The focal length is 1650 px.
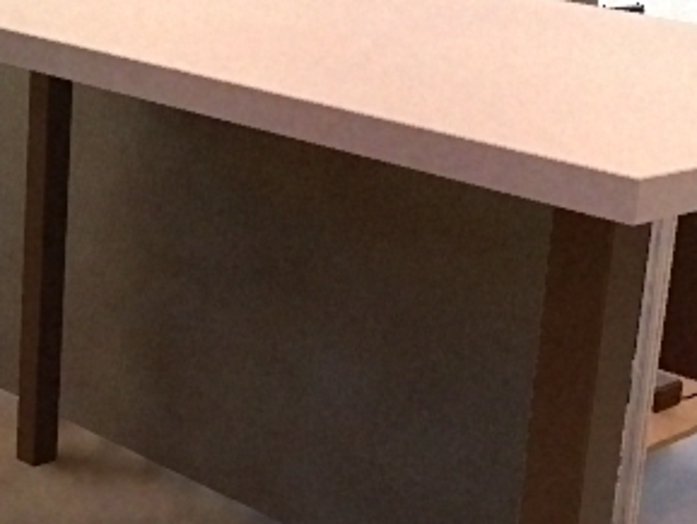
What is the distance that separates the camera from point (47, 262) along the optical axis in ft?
6.959

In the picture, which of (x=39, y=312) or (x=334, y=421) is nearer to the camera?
(x=334, y=421)

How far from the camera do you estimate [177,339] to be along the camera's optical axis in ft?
7.132

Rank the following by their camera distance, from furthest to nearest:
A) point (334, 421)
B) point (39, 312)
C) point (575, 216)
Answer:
point (39, 312) → point (334, 421) → point (575, 216)

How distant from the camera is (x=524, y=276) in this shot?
5.808 feet

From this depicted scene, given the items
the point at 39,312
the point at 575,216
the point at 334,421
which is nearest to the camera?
the point at 575,216

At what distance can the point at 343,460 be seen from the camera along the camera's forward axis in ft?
6.544

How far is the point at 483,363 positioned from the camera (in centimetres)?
182.6

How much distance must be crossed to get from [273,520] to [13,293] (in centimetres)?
57.9

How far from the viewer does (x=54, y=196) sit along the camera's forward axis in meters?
2.104

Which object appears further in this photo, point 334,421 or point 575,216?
point 334,421

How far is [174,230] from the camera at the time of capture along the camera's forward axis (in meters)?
2.148

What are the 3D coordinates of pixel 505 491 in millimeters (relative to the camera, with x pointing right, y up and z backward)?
(173, -253, -1830)

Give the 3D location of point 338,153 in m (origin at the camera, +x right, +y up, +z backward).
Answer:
(-0.011, 0.127, -1.930)

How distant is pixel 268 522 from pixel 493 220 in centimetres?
54.0

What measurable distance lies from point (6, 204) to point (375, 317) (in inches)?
28.31

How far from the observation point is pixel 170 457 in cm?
221.7

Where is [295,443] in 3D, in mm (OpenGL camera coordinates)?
(-66, -224, -2048)

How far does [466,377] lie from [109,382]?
638mm

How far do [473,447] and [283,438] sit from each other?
30.5 cm

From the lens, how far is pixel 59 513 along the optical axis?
2.060 m

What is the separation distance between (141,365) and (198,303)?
15.7 cm

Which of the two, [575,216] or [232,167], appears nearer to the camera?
[575,216]
